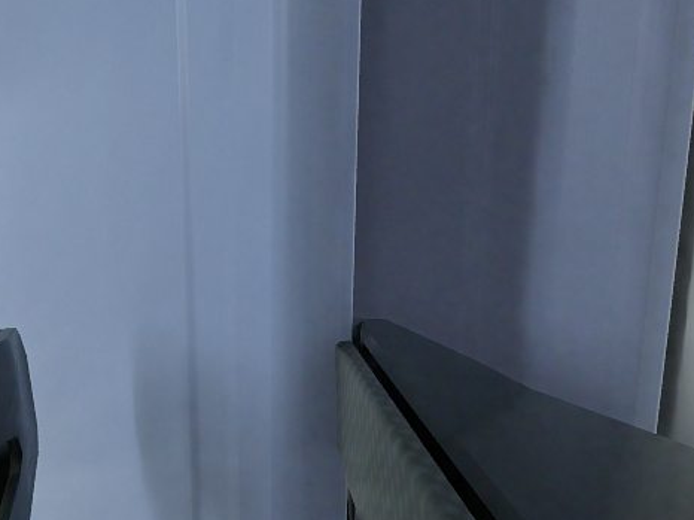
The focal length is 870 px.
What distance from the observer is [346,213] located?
2.49 inches

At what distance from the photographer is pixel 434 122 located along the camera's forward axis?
87mm

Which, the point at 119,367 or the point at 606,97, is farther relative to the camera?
the point at 119,367

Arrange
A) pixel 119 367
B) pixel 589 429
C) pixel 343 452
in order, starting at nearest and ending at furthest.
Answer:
pixel 589 429 < pixel 343 452 < pixel 119 367

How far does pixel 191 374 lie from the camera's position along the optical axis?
80 mm

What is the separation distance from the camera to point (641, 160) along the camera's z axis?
70mm

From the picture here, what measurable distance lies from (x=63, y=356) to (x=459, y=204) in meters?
0.068

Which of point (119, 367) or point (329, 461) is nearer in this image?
point (329, 461)

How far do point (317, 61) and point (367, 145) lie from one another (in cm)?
3.7

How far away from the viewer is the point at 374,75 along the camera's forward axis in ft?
0.305

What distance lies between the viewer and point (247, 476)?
0.235 ft

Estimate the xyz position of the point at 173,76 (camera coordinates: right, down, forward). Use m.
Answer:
(-0.015, -0.016, 0.074)

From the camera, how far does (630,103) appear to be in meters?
0.069

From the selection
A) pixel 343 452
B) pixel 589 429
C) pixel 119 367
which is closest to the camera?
pixel 589 429

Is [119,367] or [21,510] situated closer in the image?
[21,510]

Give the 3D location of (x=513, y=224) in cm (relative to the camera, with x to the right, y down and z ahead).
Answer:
(1.5, -0.3, 8.2)

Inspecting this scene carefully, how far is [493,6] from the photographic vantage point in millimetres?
80

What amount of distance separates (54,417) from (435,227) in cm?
7.9

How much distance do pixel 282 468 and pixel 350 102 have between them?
0.092 feet

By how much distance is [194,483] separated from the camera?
0.274 feet

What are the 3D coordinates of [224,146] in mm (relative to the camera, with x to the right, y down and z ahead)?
(-10, -9, 68)
